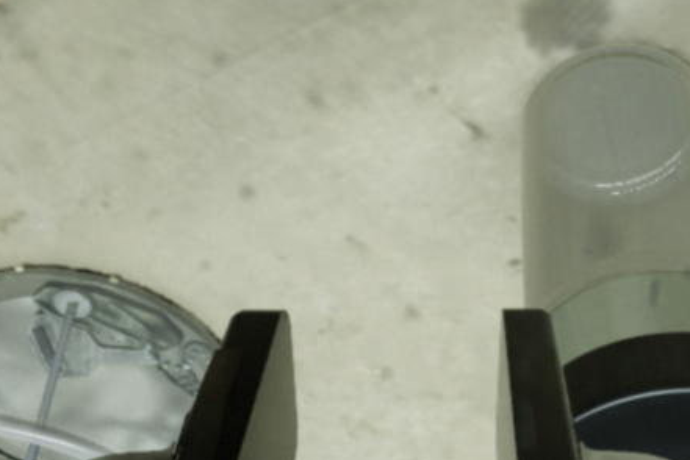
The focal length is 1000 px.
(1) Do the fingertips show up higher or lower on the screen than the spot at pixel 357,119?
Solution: lower
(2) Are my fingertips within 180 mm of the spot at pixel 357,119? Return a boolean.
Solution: true
